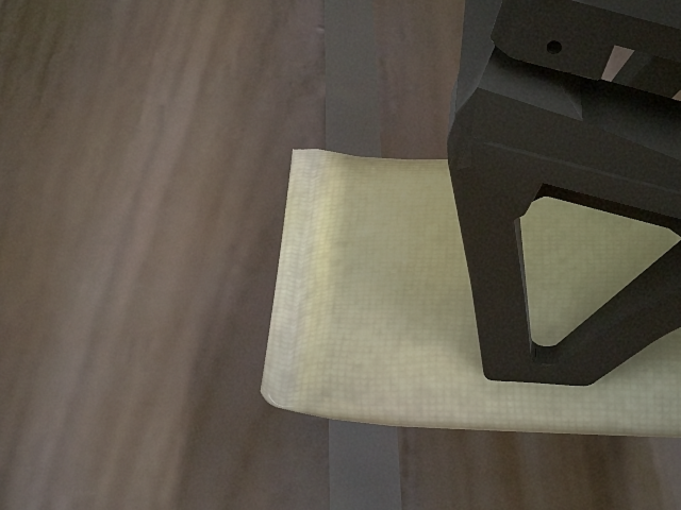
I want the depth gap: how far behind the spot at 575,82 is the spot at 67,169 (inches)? 10.7
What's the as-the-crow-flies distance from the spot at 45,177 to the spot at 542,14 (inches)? 12.4
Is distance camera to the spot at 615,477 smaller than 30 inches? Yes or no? yes
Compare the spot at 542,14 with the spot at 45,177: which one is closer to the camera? spot at 542,14
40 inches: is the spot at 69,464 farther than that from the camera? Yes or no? no
